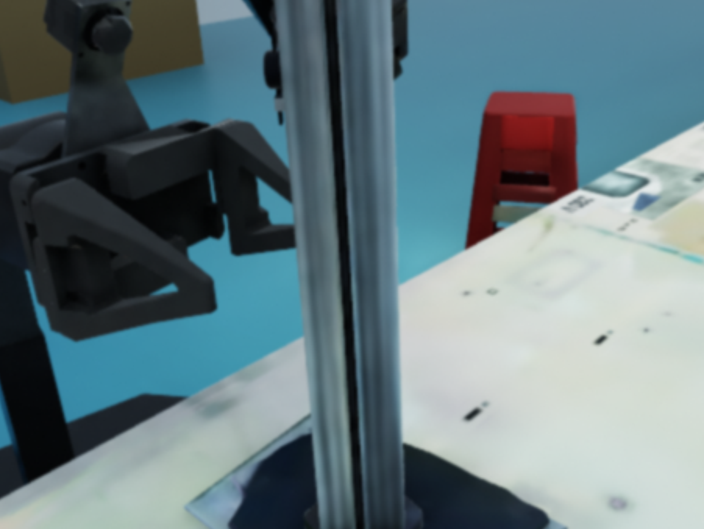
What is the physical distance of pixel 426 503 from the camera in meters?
0.365

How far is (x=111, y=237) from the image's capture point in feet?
0.978

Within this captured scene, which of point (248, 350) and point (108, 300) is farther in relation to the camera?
point (248, 350)

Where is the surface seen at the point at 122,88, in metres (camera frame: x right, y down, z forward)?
(-0.106, -0.082, 0.356)

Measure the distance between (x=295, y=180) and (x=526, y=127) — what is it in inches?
62.24

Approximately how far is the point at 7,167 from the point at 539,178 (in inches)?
71.84

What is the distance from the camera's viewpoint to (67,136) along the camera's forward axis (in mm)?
341

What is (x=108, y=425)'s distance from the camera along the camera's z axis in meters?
1.229

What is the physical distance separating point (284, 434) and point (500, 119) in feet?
4.810

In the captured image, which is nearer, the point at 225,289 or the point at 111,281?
the point at 111,281

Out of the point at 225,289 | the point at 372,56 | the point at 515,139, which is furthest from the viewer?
the point at 225,289

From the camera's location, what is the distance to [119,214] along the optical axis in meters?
0.303

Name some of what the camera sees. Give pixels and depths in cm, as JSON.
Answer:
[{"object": "silver grooved bar", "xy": [336, 155], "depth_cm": 25.6}]

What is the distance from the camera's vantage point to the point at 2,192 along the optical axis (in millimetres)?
360

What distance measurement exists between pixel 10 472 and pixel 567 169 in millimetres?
1289

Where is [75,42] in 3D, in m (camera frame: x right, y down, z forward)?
(-0.116, -0.093, 0.324)

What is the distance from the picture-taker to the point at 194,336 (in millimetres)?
1936

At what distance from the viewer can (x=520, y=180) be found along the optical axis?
2058 mm
